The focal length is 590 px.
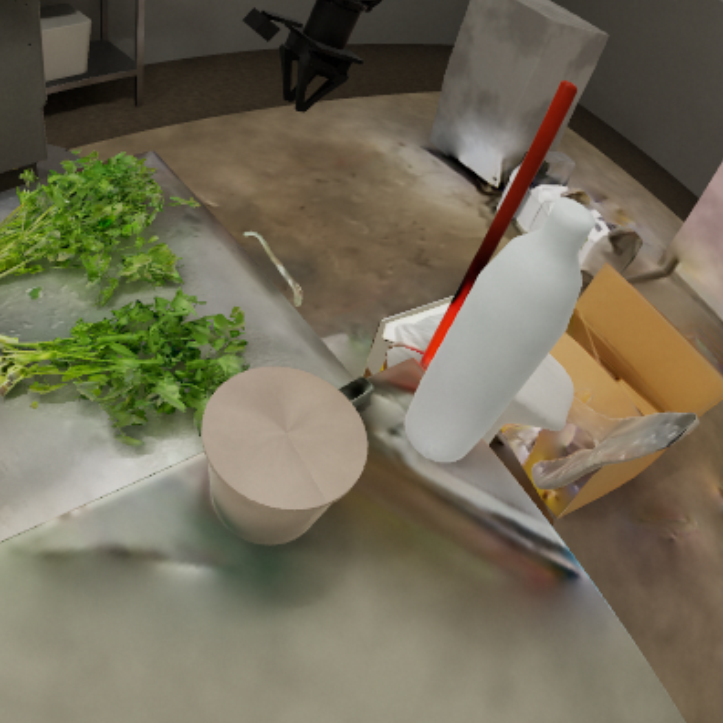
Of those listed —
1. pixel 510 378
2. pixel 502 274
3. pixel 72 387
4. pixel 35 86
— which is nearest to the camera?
pixel 502 274

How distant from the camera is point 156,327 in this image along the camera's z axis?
57.8 centimetres

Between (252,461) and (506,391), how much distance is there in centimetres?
19.4

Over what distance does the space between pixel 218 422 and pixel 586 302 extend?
57.23 inches

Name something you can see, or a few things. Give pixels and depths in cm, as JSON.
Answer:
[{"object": "plastic tub", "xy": [309, 446], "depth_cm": 37.2}, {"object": "white bottle", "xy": [543, 265], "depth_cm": 35.8}]

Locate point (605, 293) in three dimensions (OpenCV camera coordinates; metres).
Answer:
(0.689, -0.200, 1.563)

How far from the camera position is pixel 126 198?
710 mm

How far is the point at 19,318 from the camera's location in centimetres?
61.5

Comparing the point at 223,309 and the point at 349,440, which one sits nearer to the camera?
the point at 349,440

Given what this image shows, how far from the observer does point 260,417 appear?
376 millimetres

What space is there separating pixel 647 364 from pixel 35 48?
1594 mm

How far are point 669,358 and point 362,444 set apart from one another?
1.408 metres

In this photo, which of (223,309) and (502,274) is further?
(223,309)

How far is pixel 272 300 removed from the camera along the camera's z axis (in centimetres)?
73.7

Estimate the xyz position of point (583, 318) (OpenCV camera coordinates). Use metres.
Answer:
(0.637, -0.131, 1.610)

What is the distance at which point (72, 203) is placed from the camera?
2.387 feet

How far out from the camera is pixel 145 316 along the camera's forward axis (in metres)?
0.580

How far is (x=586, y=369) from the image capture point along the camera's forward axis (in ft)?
4.405
